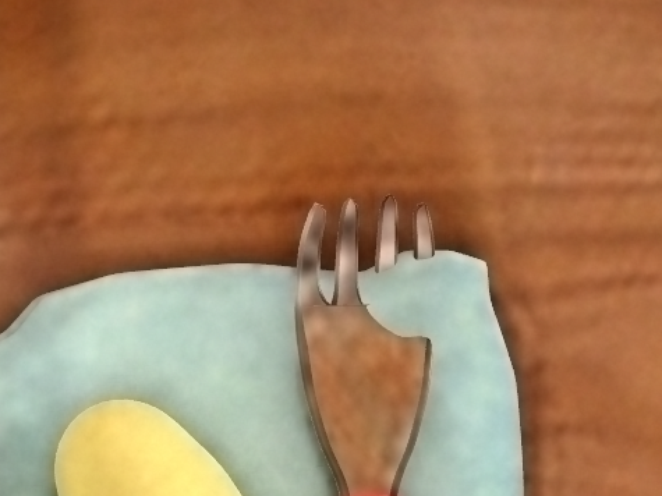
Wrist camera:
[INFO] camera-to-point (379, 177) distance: 6 inches
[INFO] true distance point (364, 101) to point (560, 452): 3 inches
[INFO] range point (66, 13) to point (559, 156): 4 inches
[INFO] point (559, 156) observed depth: 6 inches
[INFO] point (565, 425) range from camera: 6 inches
